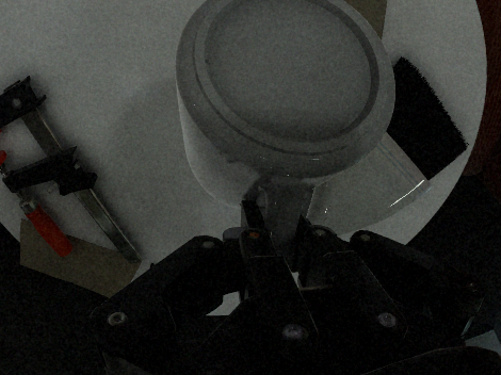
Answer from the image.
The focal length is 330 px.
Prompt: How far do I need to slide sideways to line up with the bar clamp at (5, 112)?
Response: Something like 8.4 inches to the left.

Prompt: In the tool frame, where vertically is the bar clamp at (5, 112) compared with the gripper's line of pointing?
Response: Approximately 2.1 inches up.

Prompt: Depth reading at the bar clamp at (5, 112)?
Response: Close to 9.8 inches.

